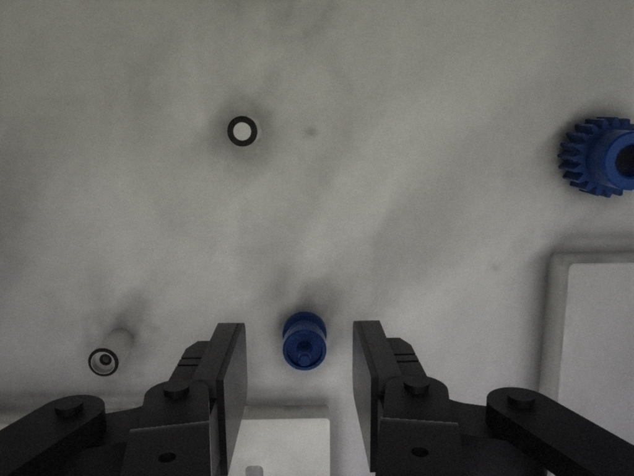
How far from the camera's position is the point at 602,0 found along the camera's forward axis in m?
0.16

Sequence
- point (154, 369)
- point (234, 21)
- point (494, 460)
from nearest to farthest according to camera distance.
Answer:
point (494, 460) < point (234, 21) < point (154, 369)

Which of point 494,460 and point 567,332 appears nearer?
point 494,460

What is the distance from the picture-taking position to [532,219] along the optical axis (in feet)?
0.57

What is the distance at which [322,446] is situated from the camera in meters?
0.18

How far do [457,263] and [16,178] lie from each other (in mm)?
131

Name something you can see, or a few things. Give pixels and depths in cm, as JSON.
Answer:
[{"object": "small blue gear", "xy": [597, 158], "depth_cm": 15.3}, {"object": "small blue cylinder", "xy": [304, 337], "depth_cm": 16.6}]

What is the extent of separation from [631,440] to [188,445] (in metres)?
0.15

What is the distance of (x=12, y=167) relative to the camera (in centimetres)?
16.7

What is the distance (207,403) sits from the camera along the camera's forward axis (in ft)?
0.35

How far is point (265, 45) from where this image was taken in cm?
16.1

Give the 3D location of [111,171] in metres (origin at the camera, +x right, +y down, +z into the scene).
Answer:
(-0.059, -0.019, 0.168)

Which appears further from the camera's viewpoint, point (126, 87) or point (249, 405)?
point (249, 405)

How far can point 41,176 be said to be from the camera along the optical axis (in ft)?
0.55

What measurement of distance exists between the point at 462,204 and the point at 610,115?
0.160 feet

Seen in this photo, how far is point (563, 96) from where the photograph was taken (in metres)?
0.17

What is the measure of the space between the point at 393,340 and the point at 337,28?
8.6cm

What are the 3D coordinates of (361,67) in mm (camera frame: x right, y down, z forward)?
(12, -48, 163)
